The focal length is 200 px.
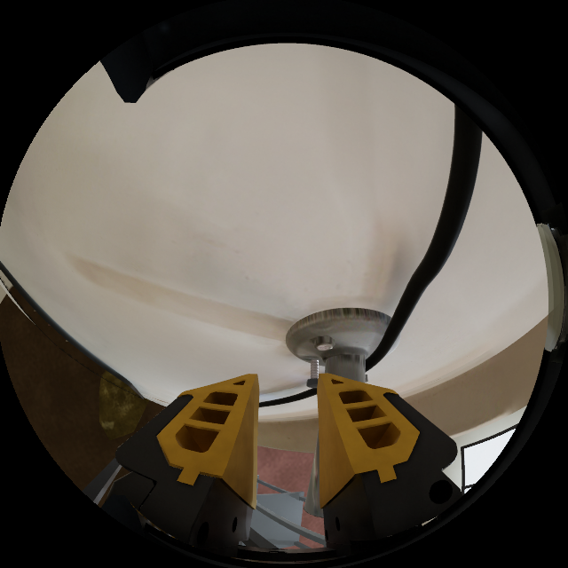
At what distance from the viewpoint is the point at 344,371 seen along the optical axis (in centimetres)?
10.0

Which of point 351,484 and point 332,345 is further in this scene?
point 332,345

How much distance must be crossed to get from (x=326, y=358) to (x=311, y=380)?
0.019 meters

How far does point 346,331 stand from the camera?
0.096 m

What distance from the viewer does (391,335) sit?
0.087 m

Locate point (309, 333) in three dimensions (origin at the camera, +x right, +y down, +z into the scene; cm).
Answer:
(1.4, 2.6, 10.4)

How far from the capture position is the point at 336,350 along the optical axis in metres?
0.109

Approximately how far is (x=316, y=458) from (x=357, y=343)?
0.069 meters

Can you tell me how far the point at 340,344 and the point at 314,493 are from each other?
0.088 m

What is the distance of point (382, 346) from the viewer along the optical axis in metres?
0.098

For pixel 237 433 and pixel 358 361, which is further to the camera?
pixel 358 361

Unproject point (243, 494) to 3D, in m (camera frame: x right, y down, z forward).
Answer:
(-0.012, 0.062, 0.034)

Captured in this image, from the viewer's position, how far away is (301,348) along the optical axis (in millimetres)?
119

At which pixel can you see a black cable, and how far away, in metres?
(461, 185), 0.031 metres

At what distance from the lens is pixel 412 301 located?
69 mm

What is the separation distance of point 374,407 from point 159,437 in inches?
2.50

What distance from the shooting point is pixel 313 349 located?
11.7 centimetres

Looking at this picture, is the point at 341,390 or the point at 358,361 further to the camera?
the point at 358,361
